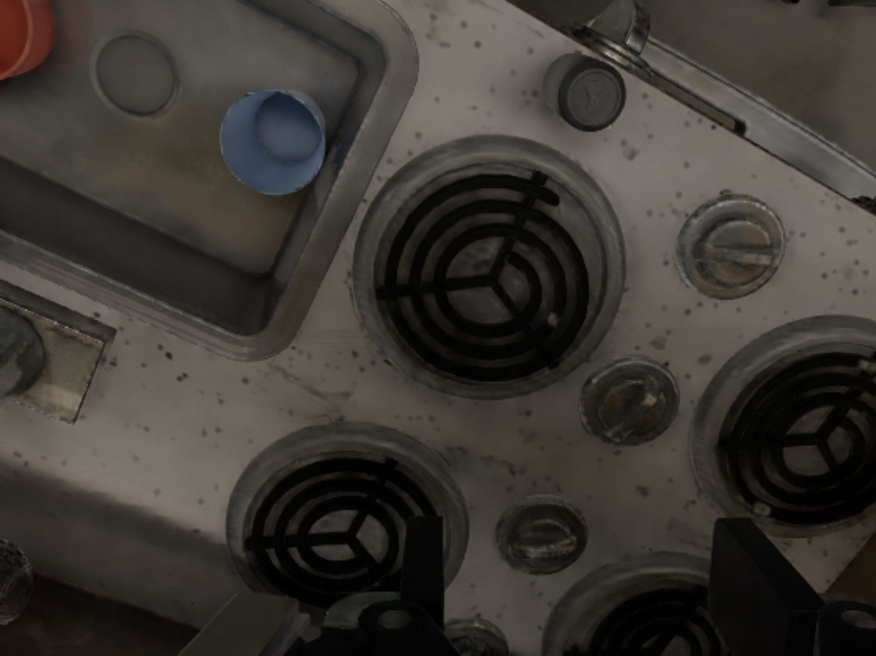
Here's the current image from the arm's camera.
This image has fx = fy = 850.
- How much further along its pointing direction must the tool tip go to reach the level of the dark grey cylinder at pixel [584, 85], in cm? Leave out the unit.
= 19.9
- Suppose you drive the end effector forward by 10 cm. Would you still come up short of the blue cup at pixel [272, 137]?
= Yes
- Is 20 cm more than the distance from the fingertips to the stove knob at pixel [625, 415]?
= No
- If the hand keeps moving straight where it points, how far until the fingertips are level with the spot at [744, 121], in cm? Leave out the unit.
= 38.9
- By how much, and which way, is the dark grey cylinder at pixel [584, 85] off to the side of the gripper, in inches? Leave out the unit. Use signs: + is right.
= 1.2
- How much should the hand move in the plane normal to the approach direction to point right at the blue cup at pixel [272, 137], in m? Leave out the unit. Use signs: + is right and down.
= -0.116, -0.082
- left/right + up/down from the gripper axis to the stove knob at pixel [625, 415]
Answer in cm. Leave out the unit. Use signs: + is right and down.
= 6.9, 5.8
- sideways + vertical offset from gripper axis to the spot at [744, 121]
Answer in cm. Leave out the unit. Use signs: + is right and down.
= 16.2, -9.2
